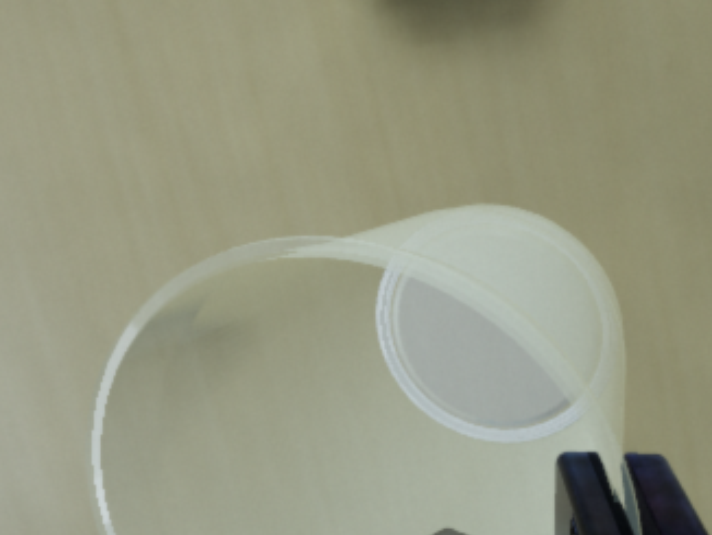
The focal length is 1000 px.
Camera distance of the spot at pixel (193,182)?
A. 31.5 cm
B. 19.4 cm
C. 12.0 cm
D. 51.1 cm
A
Camera distance of the spot at pixel (601,256)?
A. 14.5 cm
B. 54.1 cm
C. 7.5 cm
D. 28.0 cm
D
Camera distance of the spot at pixel (269,27)?
A. 29.6 cm
B. 17.4 cm
C. 10.2 cm
D. 50.5 cm
A
Camera distance of the spot at pixel (512,42)?
A. 9.1 cm
B. 15.8 cm
C. 27.6 cm
D. 48.0 cm
C
Camera distance of the spot at pixel (689,477)?
A. 20.0 cm
B. 41.0 cm
C. 28.6 cm
C
Camera distance of the spot at pixel (560,103)?
A. 27.5 cm
B. 14.1 cm
A
